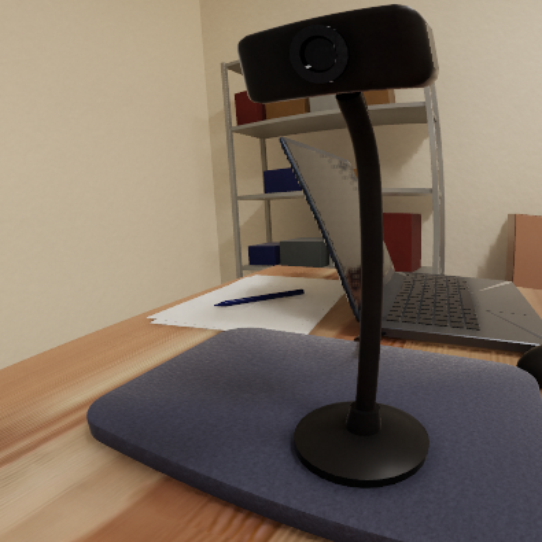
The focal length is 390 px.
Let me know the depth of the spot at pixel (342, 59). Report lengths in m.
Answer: 0.119
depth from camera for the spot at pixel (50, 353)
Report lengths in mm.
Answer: 390
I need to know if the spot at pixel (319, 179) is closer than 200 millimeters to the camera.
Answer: no
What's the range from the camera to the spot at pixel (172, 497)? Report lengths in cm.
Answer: 17.3
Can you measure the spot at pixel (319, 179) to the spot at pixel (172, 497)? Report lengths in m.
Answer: 0.375
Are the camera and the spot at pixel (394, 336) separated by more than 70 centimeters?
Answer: no
